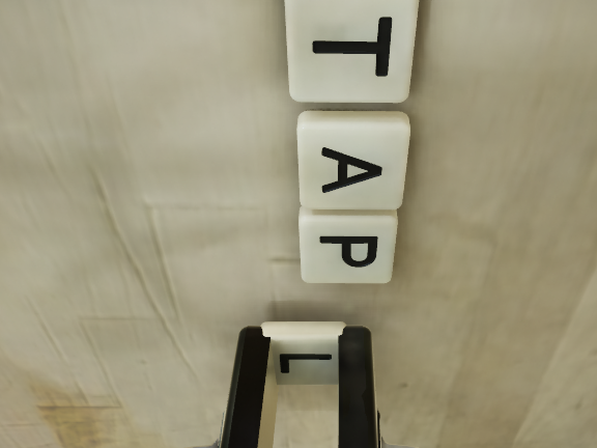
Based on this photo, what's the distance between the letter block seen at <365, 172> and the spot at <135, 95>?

4.1 cm

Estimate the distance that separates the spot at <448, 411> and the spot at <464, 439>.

1.8 cm

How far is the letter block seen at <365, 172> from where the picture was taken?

9.9 cm

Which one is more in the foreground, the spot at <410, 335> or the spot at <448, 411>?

the spot at <410, 335>

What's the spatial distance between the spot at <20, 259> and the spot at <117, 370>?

4.3 cm

